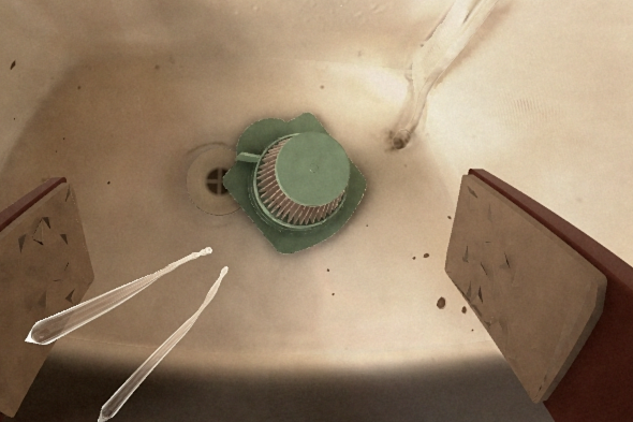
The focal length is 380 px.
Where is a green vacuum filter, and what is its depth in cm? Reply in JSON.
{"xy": [295, 190], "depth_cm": 19.9}
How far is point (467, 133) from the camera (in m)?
0.244
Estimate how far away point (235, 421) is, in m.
0.191
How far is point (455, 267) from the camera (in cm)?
7.1
